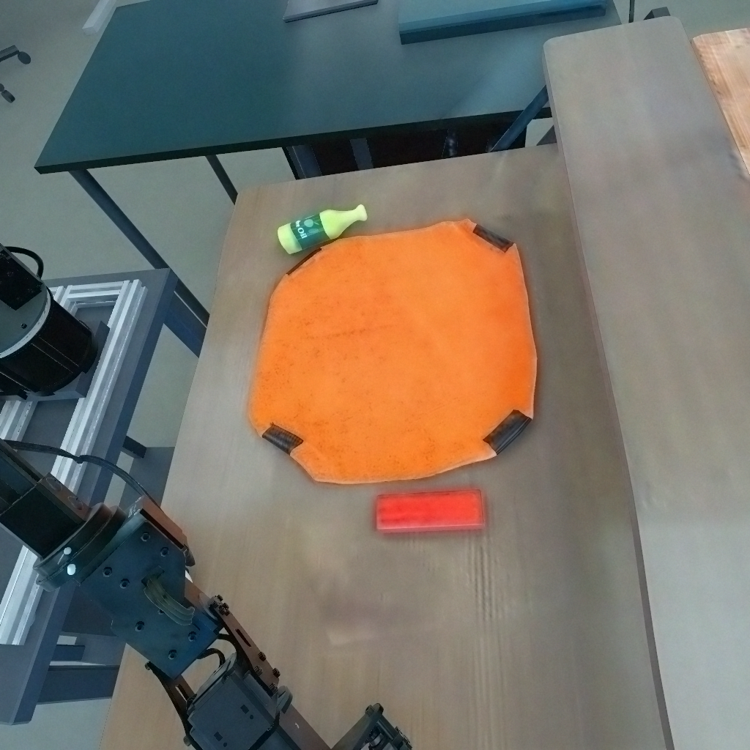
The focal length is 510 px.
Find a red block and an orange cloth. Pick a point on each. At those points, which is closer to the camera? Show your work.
Red block: at (396, 513), depth: about 42.1 cm
Orange cloth: at (357, 401), depth: about 49.5 cm
Comparison: 42.1 < 49.5
Closer to the camera: red block
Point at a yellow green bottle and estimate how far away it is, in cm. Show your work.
Position in the image: (319, 231)
Edge pixels: (280, 242), (366, 211)
Size in the image = sqrt((366 - 280)^2 + (242 - 211)^2) = 91 px
Actual size: about 10.4 cm
Depth = focal length * actual size / size in the image = 510 * 10.4 / 91 = 58.3 cm
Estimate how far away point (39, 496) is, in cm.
24.6
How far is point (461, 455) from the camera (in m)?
0.443
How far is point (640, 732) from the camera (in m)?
0.332
